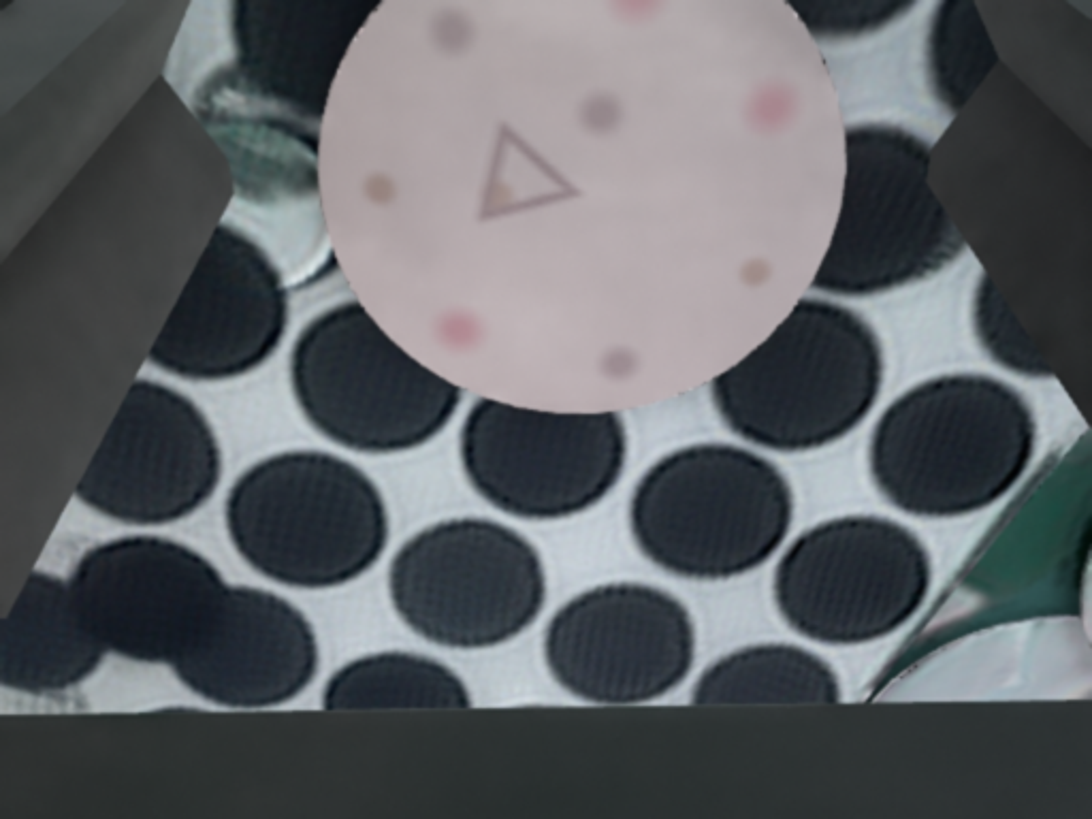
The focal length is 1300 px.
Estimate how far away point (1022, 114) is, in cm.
9.8
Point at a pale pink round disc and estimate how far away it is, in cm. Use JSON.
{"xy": [700, 154], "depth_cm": 12.2}
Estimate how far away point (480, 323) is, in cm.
13.1
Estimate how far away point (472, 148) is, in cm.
12.1
